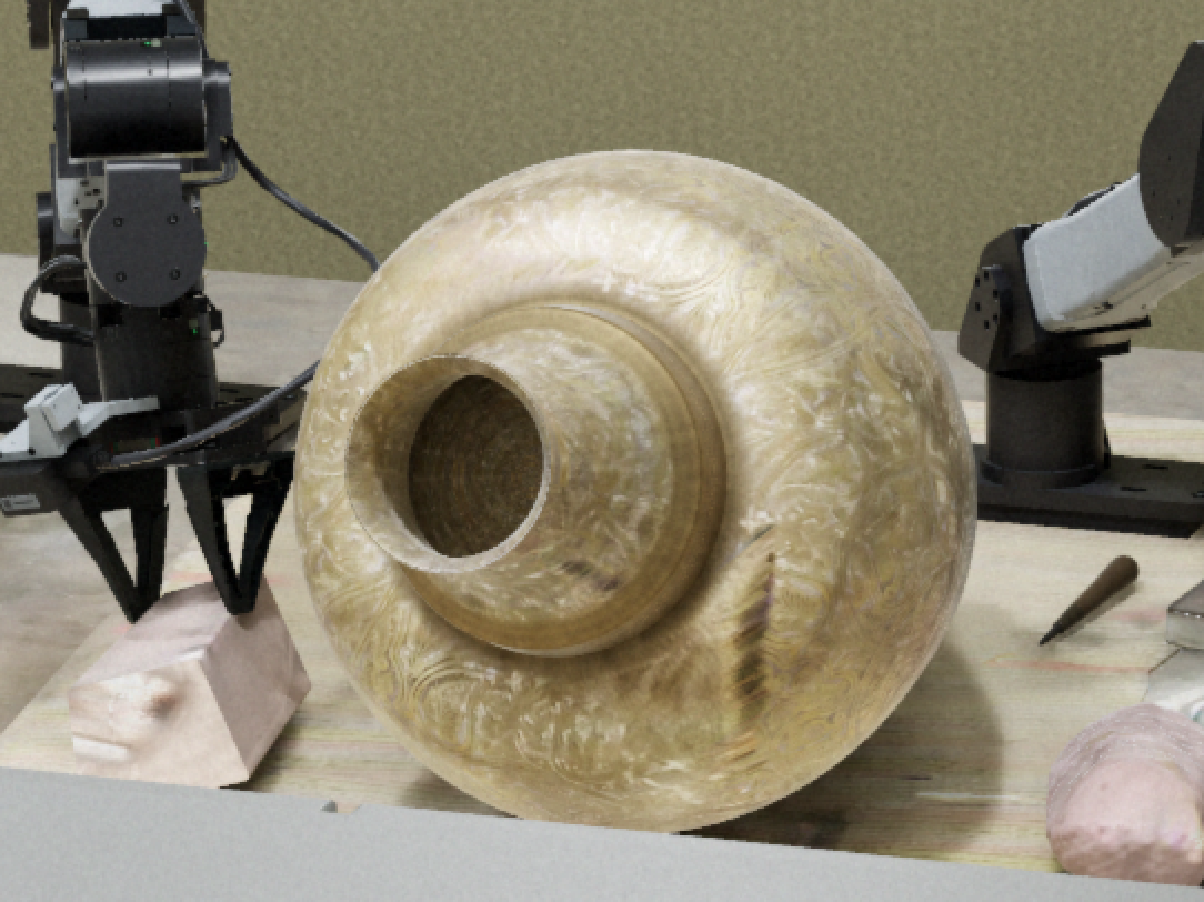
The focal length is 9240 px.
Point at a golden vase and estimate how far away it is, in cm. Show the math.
Position in the image: (518, 536)
Opposite edges: (391, 734), (872, 252)
Apparent size = sqrt((872 - 391)^2 + (734 - 252)^2) = 681 px
Real size: about 31.7 cm
Distance from the camera = focal length * real size / apparent size = 9240 * 31.7 / 681 = 430.1 cm
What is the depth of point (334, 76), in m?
5.29
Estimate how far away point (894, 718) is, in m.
4.57
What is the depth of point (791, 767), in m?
4.30
